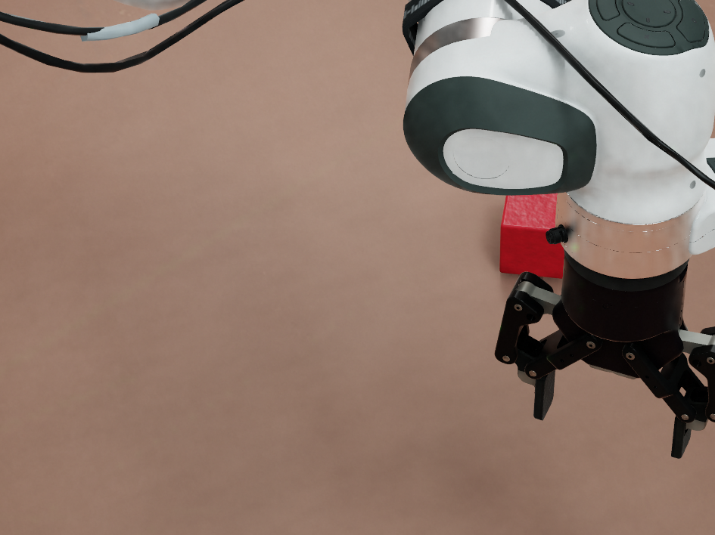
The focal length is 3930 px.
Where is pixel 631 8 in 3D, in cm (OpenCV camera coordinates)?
(15.6, -14.7, 223.0)

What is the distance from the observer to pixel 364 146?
3.002m

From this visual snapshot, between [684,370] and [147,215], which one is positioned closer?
[684,370]

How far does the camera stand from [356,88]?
3049 mm

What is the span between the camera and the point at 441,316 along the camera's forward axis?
9.420ft

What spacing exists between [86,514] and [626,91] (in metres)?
0.672

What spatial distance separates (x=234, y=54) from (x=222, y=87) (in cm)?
4.0

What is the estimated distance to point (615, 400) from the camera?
2.810 meters

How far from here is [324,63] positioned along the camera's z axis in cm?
307.0

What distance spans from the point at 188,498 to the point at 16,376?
0.573 feet

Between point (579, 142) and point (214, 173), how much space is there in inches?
30.52

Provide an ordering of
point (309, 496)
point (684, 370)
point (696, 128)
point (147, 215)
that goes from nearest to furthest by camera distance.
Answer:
1. point (696, 128)
2. point (684, 370)
3. point (309, 496)
4. point (147, 215)

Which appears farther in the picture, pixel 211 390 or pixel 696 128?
pixel 211 390

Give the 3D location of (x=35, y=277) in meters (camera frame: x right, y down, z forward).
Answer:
(-0.238, 0.008, 2.904)

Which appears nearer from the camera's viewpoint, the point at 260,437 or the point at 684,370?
the point at 684,370

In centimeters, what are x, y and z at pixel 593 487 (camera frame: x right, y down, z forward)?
(16.5, 15.4, 275.1)

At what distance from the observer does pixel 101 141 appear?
300.8cm

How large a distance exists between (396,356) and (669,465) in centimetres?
22.0

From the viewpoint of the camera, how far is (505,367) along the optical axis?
2834mm

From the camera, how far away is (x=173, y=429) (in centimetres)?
279.3

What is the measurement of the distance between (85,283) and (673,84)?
783 millimetres

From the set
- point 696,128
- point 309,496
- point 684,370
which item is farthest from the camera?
point 309,496

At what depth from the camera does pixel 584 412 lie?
110.30 inches
